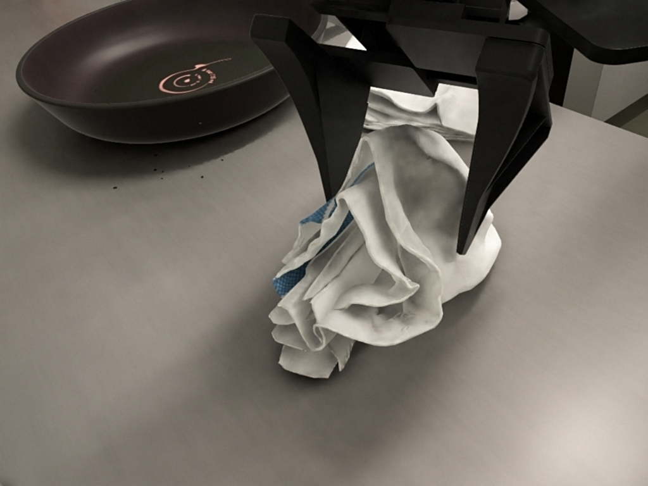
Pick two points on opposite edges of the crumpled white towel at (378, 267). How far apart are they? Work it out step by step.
Physical size ≈ 15.1 cm
Opposite edges: (300, 374), (459, 157)
Apparent size = √((459 - 300)² + (374 - 157)²) = 269 px
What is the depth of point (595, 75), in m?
1.722
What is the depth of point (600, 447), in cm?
24.9
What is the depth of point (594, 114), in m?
1.851
